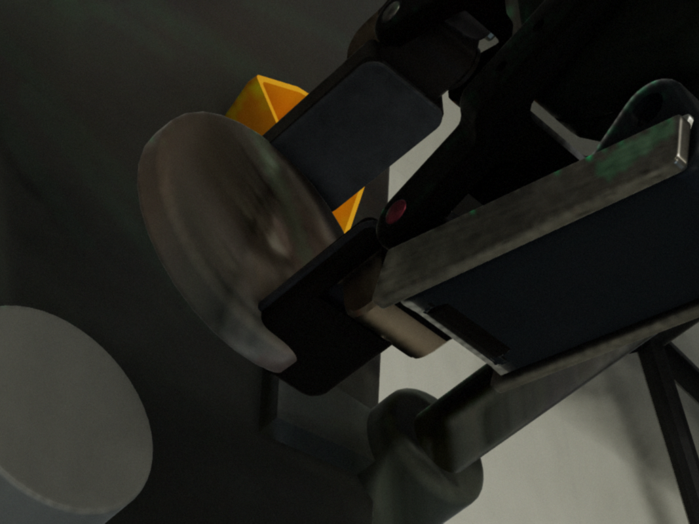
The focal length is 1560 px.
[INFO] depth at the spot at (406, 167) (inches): 90.3
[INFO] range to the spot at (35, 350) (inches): 11.3
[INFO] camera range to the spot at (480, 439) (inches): 17.4
